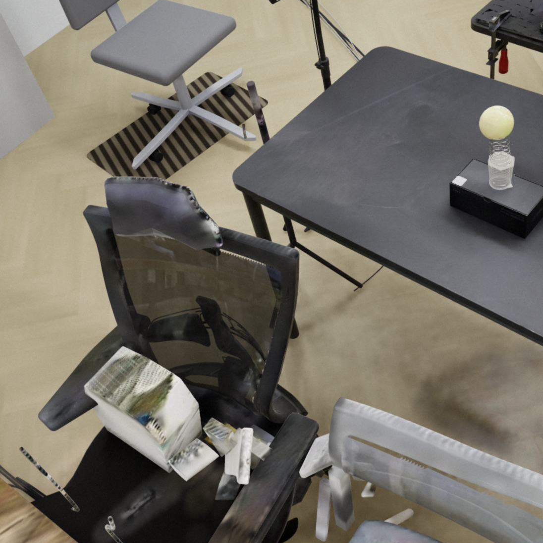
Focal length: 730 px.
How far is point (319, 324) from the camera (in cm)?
248.7
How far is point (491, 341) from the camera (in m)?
2.338
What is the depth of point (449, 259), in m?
1.637
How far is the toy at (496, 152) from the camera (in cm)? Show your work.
Physical size ~ 19.4 cm
Endpoints: (496, 105), (497, 189)
Size in the image = sqrt((497 - 496)**2 + (189 - 105)**2) = 84 px
Distance from the camera = focal length * physical size / size in the image = 730 * 19.4 / 84 = 168.6 cm
